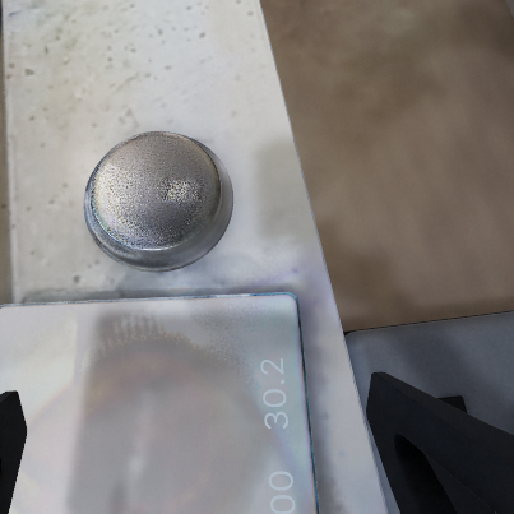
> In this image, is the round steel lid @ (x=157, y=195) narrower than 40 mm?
No.
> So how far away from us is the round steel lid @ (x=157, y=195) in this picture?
Around 190 mm.
